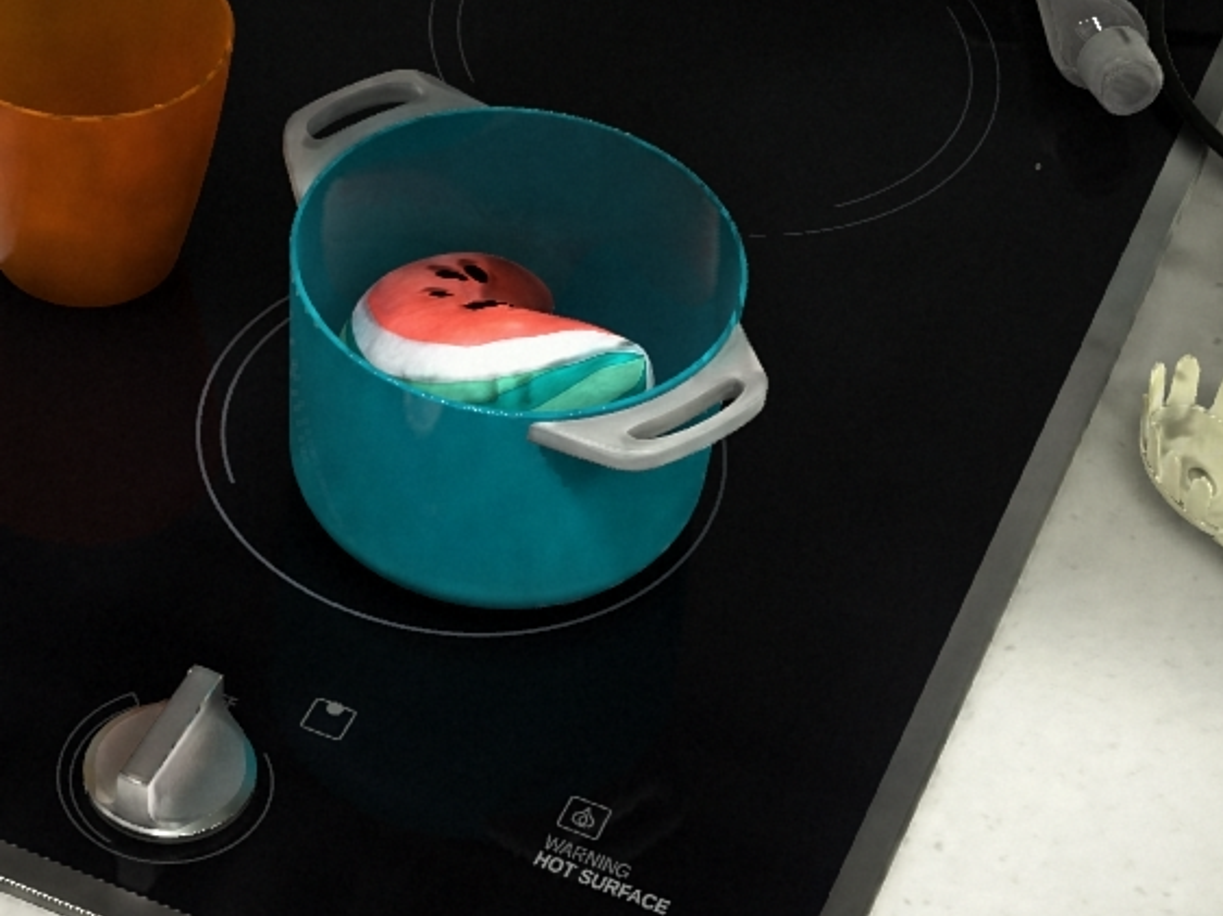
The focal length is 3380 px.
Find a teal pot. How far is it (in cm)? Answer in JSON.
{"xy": [577, 229], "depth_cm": 89.9}
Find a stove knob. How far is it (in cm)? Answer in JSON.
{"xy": [157, 751], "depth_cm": 79.1}
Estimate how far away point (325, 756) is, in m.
0.823
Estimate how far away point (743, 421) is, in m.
0.809
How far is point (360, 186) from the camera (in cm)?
86.8
